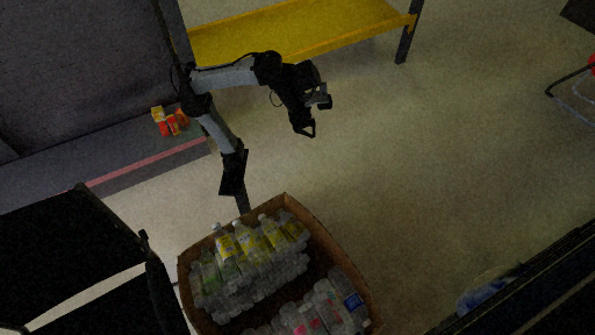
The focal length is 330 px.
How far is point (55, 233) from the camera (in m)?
0.826
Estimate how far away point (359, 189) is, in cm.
185.8
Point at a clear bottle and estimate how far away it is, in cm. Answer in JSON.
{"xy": [355, 301], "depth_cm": 114.4}
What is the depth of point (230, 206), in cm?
179.6
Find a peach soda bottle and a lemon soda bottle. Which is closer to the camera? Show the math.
Peach soda bottle: at (298, 319), depth ≈ 102.5 cm
Lemon soda bottle: at (252, 247), depth ≈ 117.3 cm
Compare the depths: 102.5 < 117.3
Closer to the camera: peach soda bottle
